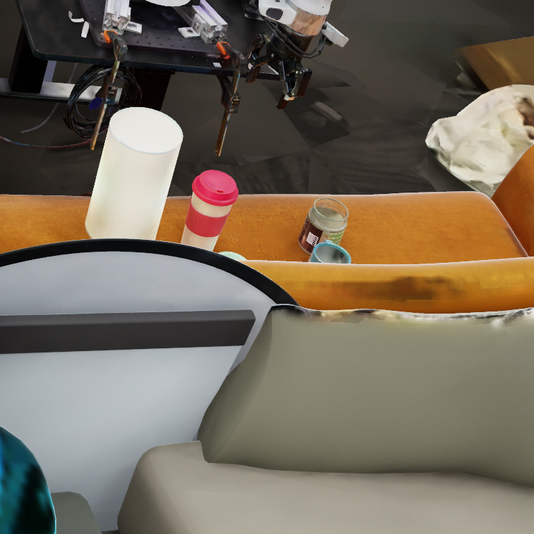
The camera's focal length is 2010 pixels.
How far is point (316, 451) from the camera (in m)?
3.458
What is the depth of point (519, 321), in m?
3.409
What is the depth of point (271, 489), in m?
3.450
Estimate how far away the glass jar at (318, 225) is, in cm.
432.1
